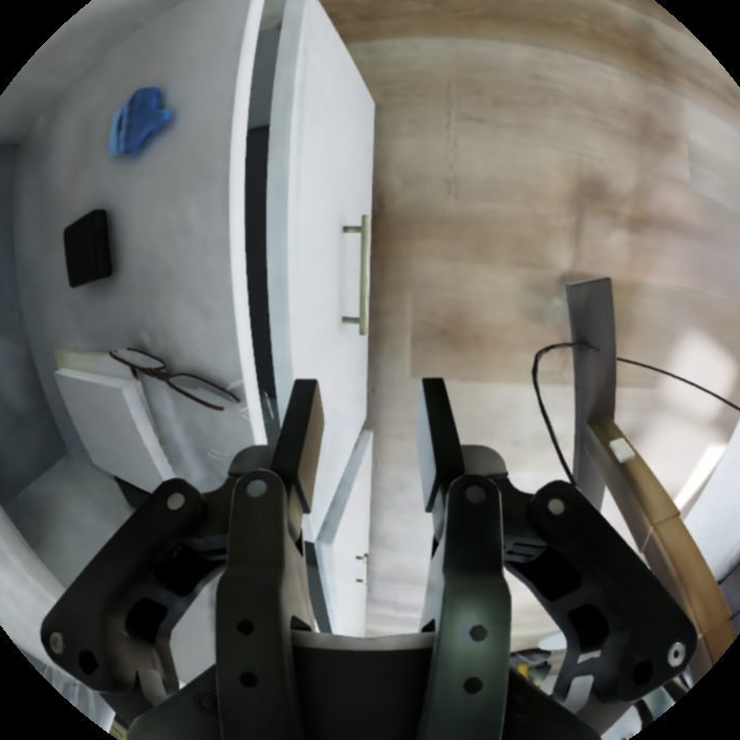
Quick one: depth of the brown spectacles seen at (247, 397)?
a) 0.9 inches b) 7.3 inches c) 3.6 inches d) 1.7 inches
Answer: b
Is it the surface at (267, 473) or the surface at (108, 324) that's closer to the camera?
a) the surface at (108, 324) b) the surface at (267, 473)
Answer: b
What's the z-distance of the white rectangular block seen at (117, 448) from the camera?
a) 19.3 inches b) 9.7 inches
Answer: b
Who's closer to the camera, the surface at (157, 115) or the surface at (64, 464)?
a) the surface at (157, 115) b) the surface at (64, 464)
Answer: a
So how far away from us is the surface at (322, 17) in this picture?
a) 1.9 inches b) 3.2 inches c) 5.4 inches d) 9.1 inches
Answer: c
Depth of the surface at (549, 78) from the viewer?
a) 37.9 inches b) 64.8 inches c) 12.9 inches d) 22.1 inches
Answer: c
How far into the scene is the surface at (504, 599), counting from the camera?
a) 0.8 inches b) 2.8 inches c) 0.4 inches d) 1.5 inches
Answer: d
